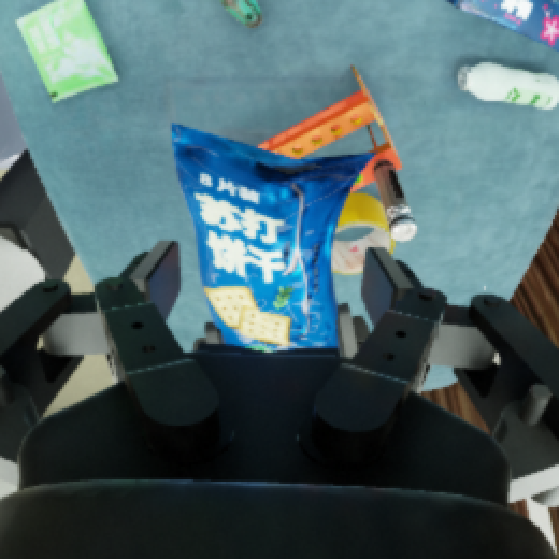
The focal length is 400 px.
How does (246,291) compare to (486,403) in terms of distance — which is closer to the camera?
(486,403)

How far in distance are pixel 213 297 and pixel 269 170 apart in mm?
55

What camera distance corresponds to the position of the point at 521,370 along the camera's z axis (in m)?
0.08

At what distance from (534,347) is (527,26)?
1.086 ft

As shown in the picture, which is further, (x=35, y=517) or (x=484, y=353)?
(x=484, y=353)

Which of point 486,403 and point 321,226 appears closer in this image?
point 486,403

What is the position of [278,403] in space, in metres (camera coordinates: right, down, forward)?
(0.000, 0.023, 0.073)

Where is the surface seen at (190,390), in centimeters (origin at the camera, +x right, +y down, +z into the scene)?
(-1.4, 1.8, 6.2)

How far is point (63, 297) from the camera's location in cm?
9.8

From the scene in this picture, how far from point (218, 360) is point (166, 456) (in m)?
0.03

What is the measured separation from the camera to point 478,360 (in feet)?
0.34

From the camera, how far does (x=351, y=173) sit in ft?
0.40

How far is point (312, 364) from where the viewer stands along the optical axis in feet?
0.27

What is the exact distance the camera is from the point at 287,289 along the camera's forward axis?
0.14m

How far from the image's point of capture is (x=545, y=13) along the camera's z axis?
0.25m

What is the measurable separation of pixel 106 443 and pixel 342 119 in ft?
1.03

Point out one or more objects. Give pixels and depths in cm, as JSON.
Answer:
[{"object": "blue cookie pack", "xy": [269, 233], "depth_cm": 13.0}, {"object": "green flat packet", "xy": [61, 26], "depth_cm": 28.7}, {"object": "orange rack", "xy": [345, 121], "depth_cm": 31.8}]

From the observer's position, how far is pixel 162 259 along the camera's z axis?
12.9 centimetres
